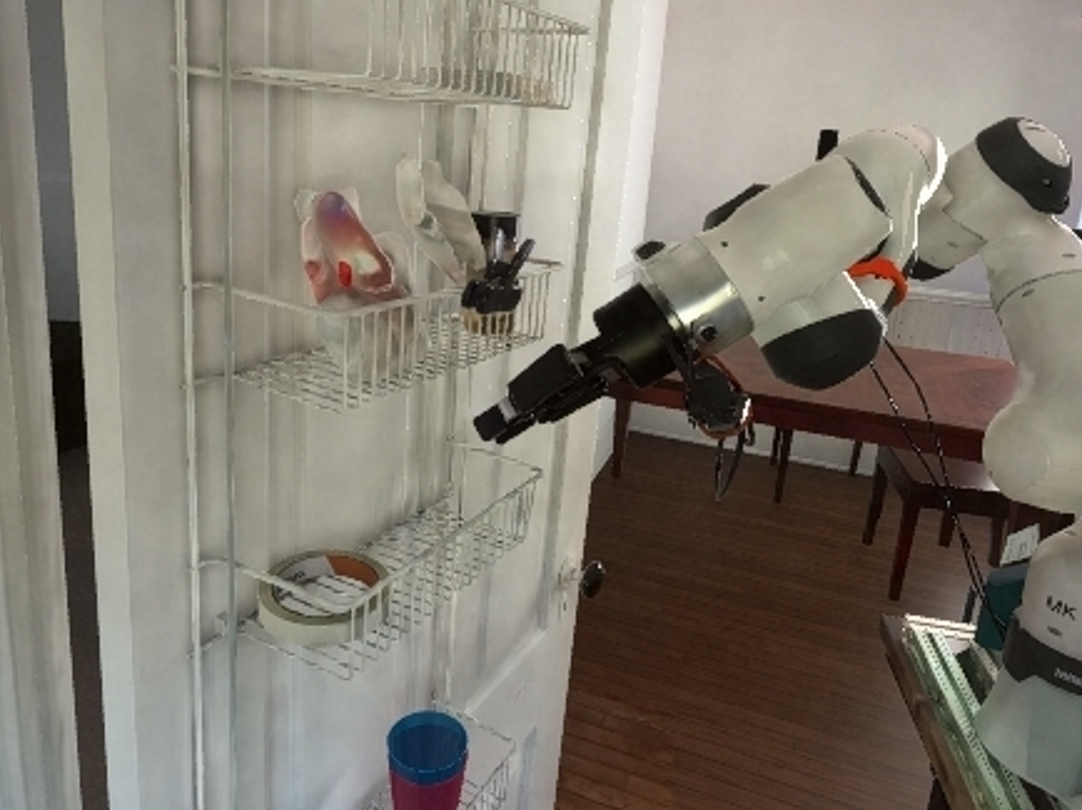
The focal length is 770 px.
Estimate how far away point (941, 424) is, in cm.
211.3
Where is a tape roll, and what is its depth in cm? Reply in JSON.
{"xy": [317, 636], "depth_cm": 54.3}
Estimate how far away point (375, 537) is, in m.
0.716
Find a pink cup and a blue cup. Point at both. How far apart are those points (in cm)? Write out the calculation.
Pink cup: pixel (450, 796), depth ≈ 71.7 cm
Blue cup: pixel (432, 741), depth ≈ 77.4 cm
Difference in the image plane ≈ 3.0 cm
Depth difference = 77.4 - 71.7 = 5.7 cm
Total distance = √(difference in the image plane² + depth difference²) = √(3.0² + 5.7²) = 6.4 cm
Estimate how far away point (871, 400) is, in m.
2.289
